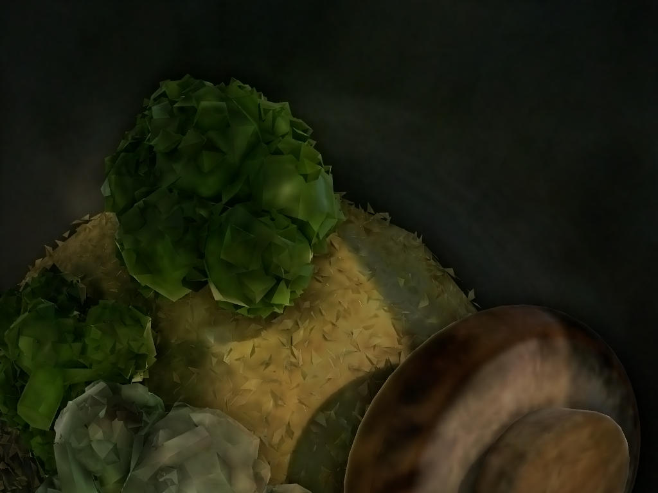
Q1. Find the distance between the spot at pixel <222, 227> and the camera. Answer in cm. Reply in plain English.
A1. Measured from the camera, the spot at pixel <222, 227> is 5.2 centimeters away.

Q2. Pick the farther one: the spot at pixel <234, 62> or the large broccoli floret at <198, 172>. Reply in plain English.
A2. Depth comparison of the spot at pixel <234, 62> and the large broccoli floret at <198, 172>: the farther is the spot at pixel <234, 62>.

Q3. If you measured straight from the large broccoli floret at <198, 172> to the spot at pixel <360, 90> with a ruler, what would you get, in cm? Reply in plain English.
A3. Straight-line distance, the large broccoli floret at <198, 172> to the spot at pixel <360, 90>: 6.0 centimeters.

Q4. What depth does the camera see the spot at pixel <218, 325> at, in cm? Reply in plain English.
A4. Seen from the camera, the spot at pixel <218, 325> lies at a depth of 6.7 centimeters.

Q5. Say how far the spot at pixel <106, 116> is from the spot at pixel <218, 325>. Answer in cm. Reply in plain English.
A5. Measured point to point, the spot at pixel <106, 116> and the spot at pixel <218, 325> are 8.0 centimeters apart.

